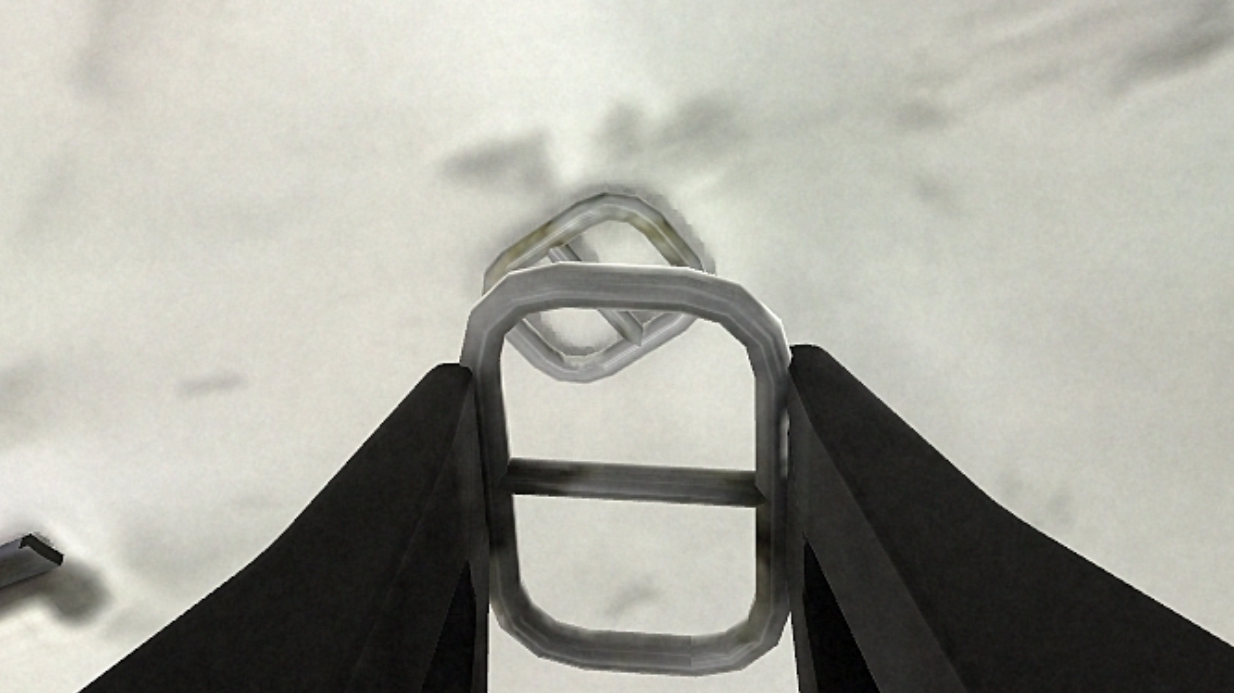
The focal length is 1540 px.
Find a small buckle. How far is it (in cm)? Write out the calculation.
Pixel: (651, 660)
Opposite edges: (481, 467), (787, 469)
Apparent span = √((787 - 481)² + (469 - 467)²) = 306 px
Physical span ≈ 2.2 cm
Depth = focal length · physical span / apparent span = 1540 · 2.2 / 306 = 11.1 cm
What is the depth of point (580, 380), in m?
0.167
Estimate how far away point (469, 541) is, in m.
0.103
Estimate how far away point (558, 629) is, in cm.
12.2
